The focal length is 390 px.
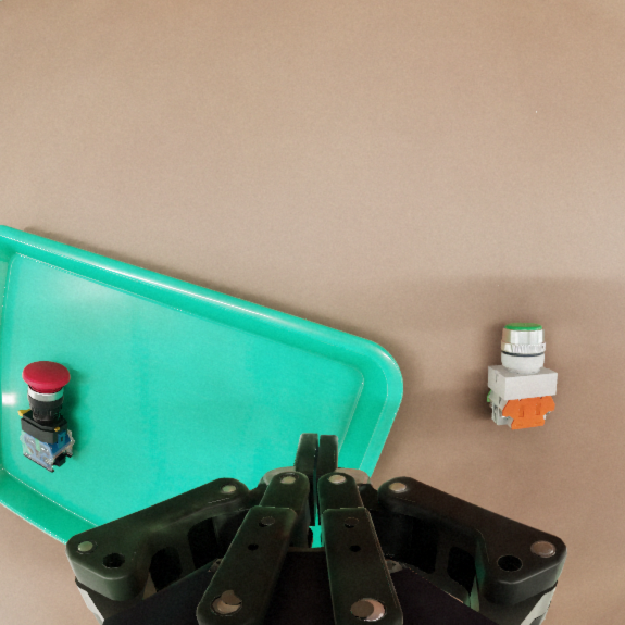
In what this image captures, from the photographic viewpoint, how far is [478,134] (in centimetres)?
21.6

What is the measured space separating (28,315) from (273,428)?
21.6 cm

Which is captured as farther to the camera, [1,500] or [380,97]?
[1,500]

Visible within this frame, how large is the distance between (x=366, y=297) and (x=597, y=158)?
19.9 centimetres

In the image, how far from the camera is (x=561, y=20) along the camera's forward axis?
197mm

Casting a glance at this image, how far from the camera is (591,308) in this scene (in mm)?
220

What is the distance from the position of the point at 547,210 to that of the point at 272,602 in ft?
0.849

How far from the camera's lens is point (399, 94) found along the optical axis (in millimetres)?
218

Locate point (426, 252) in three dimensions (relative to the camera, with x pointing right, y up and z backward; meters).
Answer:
(0.069, 0.037, -0.227)

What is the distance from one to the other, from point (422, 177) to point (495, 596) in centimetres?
22.0

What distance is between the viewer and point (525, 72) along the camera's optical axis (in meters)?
0.207

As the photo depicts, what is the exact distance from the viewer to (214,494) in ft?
0.336

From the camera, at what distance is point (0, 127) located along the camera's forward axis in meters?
0.244

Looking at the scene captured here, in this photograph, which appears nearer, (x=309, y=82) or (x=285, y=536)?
(x=285, y=536)

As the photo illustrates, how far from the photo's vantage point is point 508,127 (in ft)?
0.700

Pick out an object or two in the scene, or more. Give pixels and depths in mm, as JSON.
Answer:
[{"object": "push button", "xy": [49, 437], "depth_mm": 231}]

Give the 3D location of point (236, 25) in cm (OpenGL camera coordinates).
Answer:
(-5.8, 20.6, -22.1)

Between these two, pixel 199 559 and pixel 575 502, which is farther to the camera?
pixel 575 502
